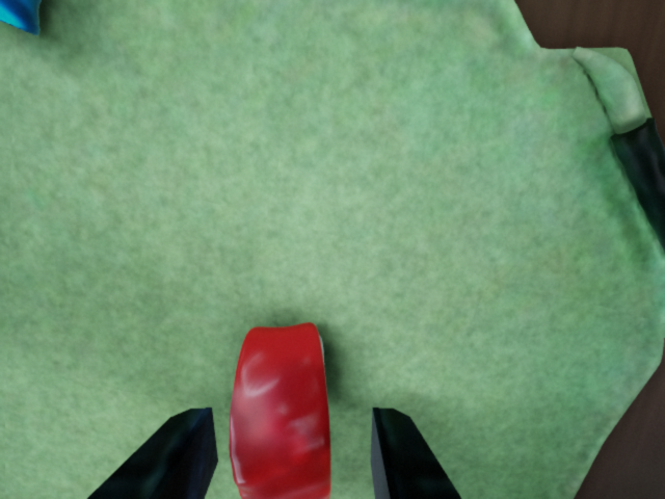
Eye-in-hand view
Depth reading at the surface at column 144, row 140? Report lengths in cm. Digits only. 9.2
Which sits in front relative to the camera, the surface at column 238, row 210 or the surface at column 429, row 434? surface at column 238, row 210
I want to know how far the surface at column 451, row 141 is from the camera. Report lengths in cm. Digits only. 9.4
